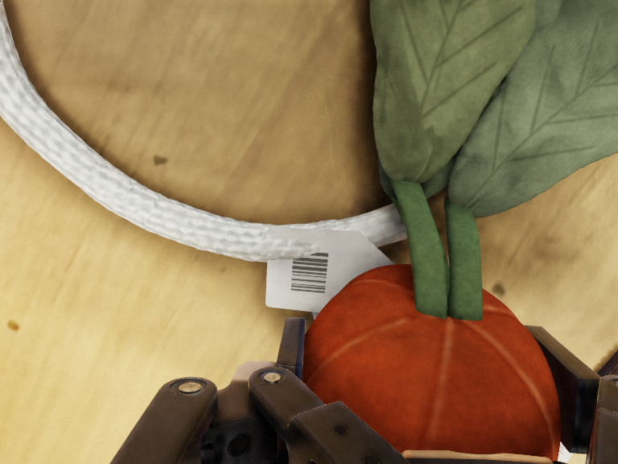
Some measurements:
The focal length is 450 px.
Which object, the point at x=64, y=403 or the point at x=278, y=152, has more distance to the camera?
The point at x=64, y=403.
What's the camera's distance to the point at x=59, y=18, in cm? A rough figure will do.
Approximately 14 cm.
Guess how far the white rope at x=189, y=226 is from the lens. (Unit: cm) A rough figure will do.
Approximately 16 cm.
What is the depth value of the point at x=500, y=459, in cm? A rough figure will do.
Approximately 9 cm.
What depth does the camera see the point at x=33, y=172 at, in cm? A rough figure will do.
Approximately 16 cm.
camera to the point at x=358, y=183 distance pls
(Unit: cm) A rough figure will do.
Approximately 17 cm.
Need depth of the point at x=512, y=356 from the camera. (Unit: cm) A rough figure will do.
Approximately 12 cm.
